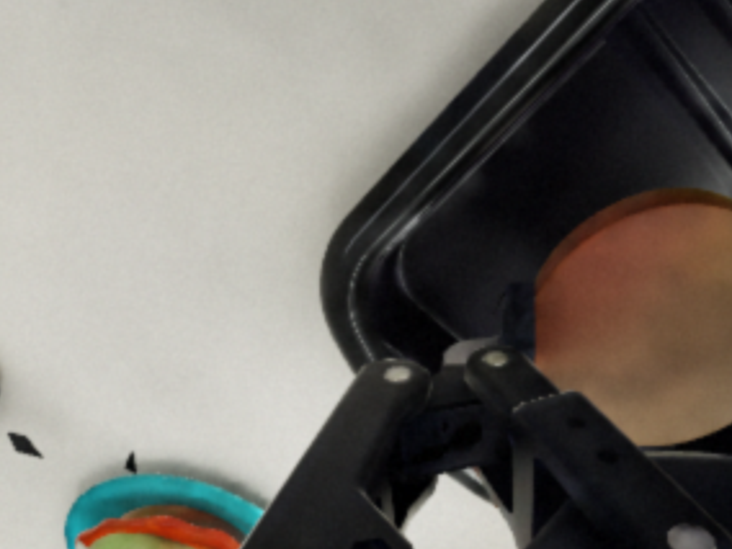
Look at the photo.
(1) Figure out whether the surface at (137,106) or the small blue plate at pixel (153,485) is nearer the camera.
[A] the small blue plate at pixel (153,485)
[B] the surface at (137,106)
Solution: B
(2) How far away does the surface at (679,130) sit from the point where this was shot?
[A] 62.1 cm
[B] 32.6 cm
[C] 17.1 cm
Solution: C
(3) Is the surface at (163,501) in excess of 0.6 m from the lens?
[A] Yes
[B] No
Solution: B
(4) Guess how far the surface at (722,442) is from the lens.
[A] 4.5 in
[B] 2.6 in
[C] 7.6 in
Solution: C
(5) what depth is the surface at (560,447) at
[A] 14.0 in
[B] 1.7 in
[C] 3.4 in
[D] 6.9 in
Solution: C
